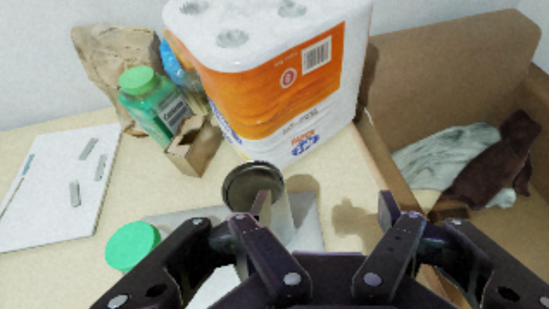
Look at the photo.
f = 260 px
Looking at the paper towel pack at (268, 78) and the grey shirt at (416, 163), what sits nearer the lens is the paper towel pack.
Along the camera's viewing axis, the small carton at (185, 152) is 55.5 cm out.
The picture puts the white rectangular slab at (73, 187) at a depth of 63.6 cm.
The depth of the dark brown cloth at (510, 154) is 68.8 cm.
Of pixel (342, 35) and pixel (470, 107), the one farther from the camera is pixel (470, 107).
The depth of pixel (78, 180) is 65.3 cm.
